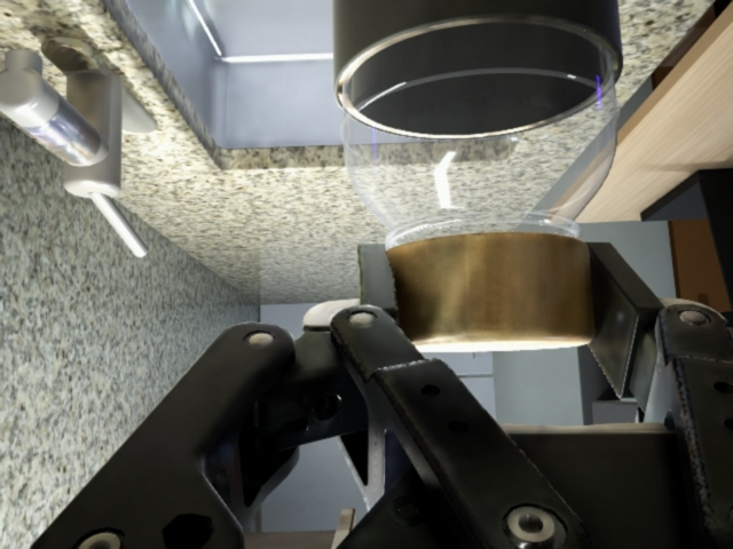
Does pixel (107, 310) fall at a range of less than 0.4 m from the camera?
no
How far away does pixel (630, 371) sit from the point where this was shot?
0.137 m
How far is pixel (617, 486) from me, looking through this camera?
0.087 m
